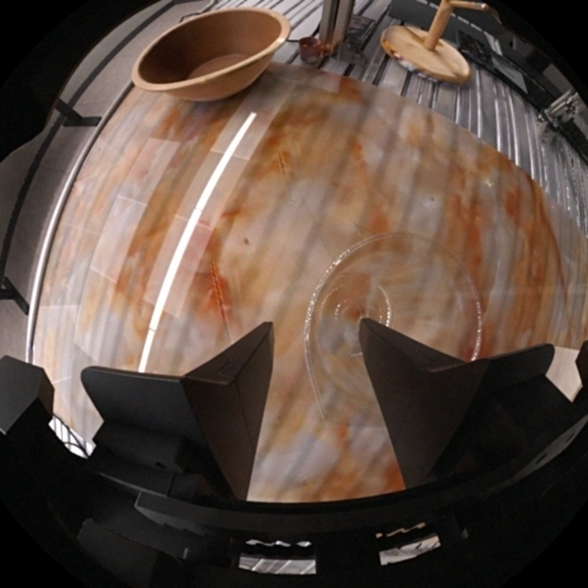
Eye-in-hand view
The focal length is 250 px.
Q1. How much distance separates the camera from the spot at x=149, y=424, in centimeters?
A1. Estimated at 4.0 cm.

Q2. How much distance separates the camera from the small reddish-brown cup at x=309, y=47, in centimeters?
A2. Estimated at 20.0 cm.

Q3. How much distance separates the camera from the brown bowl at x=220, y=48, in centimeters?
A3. Estimated at 21.8 cm.

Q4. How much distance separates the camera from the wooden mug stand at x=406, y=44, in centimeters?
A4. Estimated at 20.9 cm.

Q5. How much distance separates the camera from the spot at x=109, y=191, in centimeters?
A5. Estimated at 23.3 cm.

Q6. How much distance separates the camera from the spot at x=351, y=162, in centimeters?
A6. Estimated at 22.6 cm.

